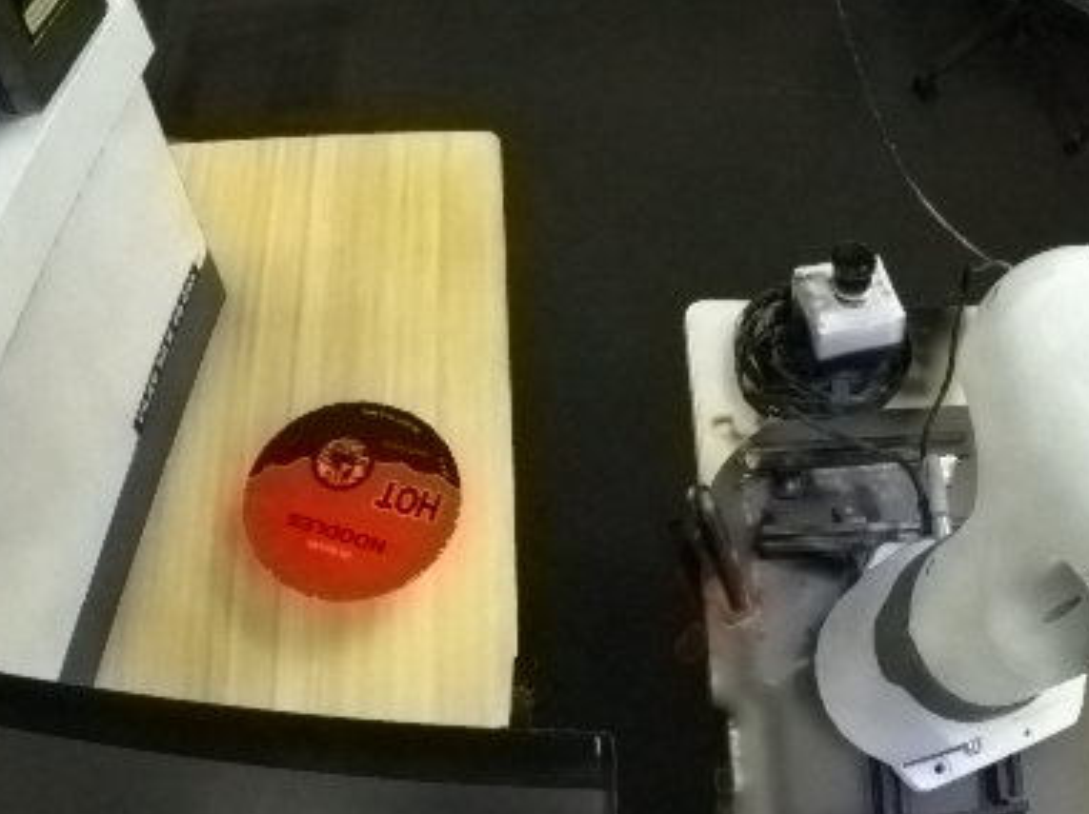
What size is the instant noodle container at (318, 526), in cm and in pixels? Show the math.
Physical size: about 14.4 cm
Opposite edges: (253, 550), (451, 452)
Size in the image = sqrt((451 - 253)^2 + (550 - 452)^2) = 221 px
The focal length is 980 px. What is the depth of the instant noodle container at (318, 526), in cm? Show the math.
Depth = focal length * physical size / size in the image = 980 * 14.4 / 221 = 63.9 cm
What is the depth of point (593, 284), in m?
1.748
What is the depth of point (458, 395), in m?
0.755
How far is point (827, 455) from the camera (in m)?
0.744
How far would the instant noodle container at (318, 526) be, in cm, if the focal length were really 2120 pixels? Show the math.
Depth = focal length * physical size / size in the image = 2120 * 14.4 / 221 = 138.1 cm
